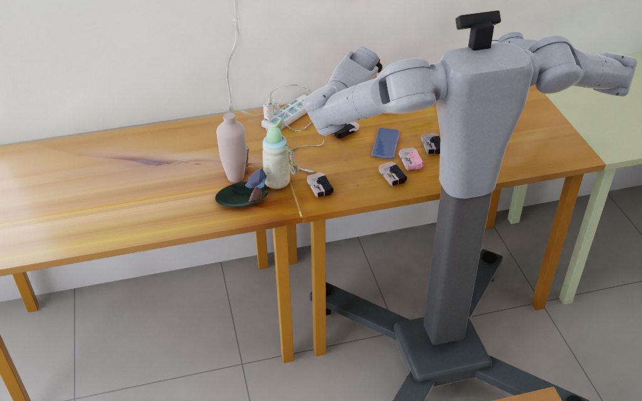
What's the camera depth reading for the pink water gun located at column 409, row 160? No need to be exact. Tell me briefly. Looks like 2.4 m.
Quick one: depth of the mobile phone located at column 385, row 146? No need to be exact. Tell me briefly. 2.5 m or so.
I'd like the distance from the camera to the cream flask located at column 274, row 140. No need to be exact. Tell me briefly. It's about 2.2 m away.
At what distance from the camera does the black water gun located at column 316, row 181 appear? No need to be exact. Tell me briefly. Maybe 2.3 m.
What depth does the camera see the spot at pixel column 553, row 351 at? No need to be exact. Tell me briefly. Somewhere near 2.8 m.
